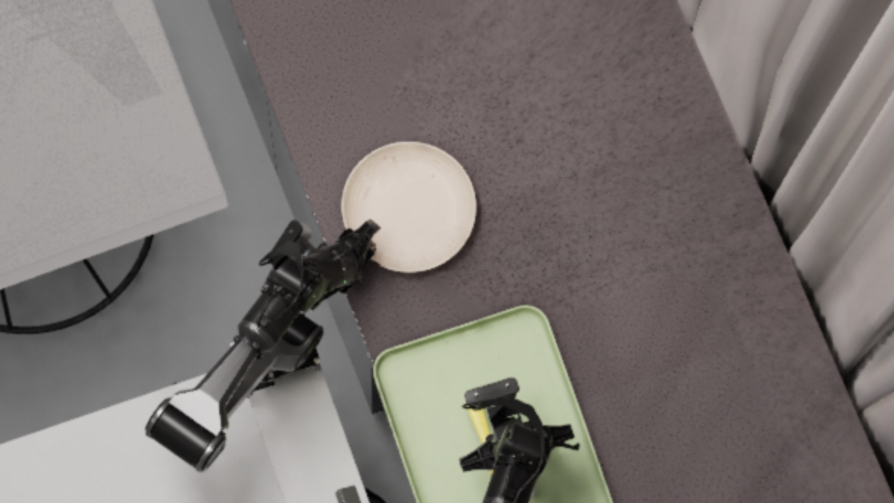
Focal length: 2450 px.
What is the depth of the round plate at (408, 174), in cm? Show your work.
Actual size ≈ 19.6 cm
Edges: (370, 153), (450, 258)
Size in pixels = √((450 − 370)² + (258 − 153)²) = 132 px
Distance = focal length × actual size ÷ size in pixels = 2450 × 19.6 ÷ 132 = 363.8 cm
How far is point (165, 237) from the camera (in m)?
4.40
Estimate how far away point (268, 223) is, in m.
4.41
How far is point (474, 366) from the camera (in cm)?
352.6
